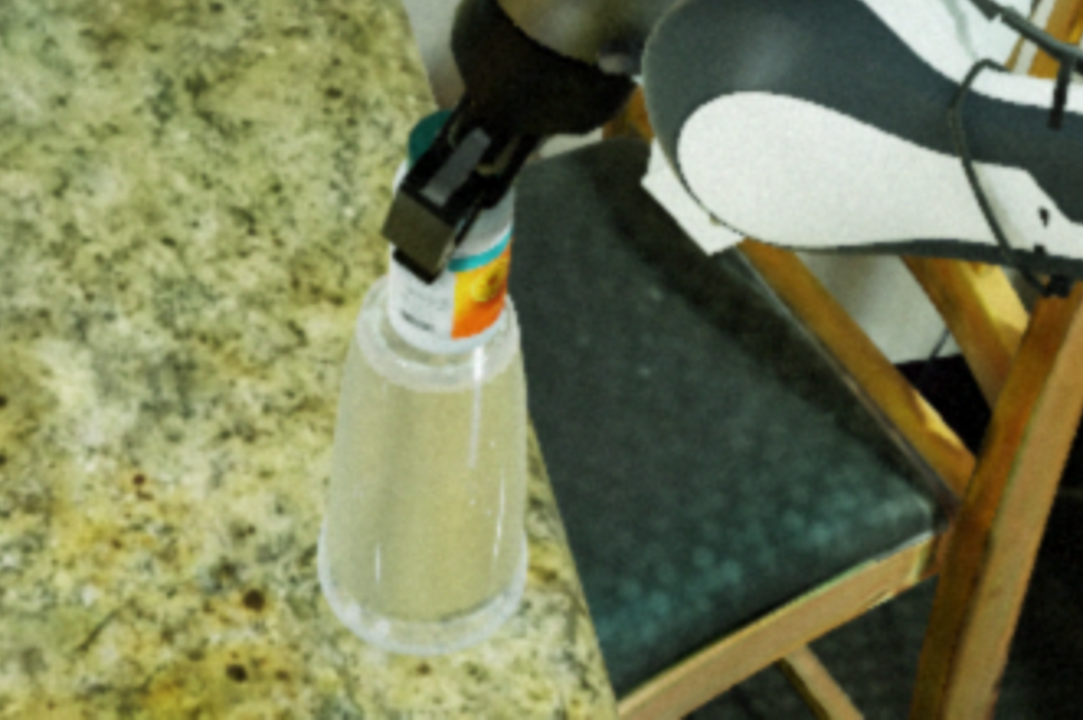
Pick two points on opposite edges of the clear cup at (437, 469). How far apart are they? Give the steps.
Actual span: about 9.0 cm
Opposite edges: (330, 454), (526, 482)
Span in the image = sqrt((526 - 330)^2 + (482 - 454)^2) = 198 px
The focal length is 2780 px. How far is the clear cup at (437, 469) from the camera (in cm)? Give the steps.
Depth = focal length * actual span / span in the image = 2780 * 9.0 / 198 = 126.4 cm
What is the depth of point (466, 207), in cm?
104.0
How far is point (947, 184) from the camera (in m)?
0.83
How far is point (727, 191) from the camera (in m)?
0.86
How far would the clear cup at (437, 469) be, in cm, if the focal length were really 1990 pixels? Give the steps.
Depth = focal length * actual span / span in the image = 1990 * 9.0 / 198 = 90.5 cm
